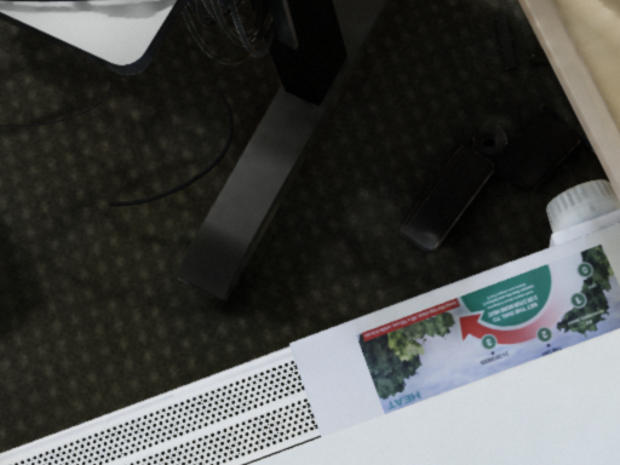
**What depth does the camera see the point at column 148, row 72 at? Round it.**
about 6 feet

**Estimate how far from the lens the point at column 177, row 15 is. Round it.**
about 3 feet

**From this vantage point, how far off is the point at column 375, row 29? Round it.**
about 6 feet

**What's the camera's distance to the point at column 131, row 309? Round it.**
about 6 feet

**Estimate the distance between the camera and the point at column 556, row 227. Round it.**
about 4 feet

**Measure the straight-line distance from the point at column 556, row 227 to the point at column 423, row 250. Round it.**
about 2 feet

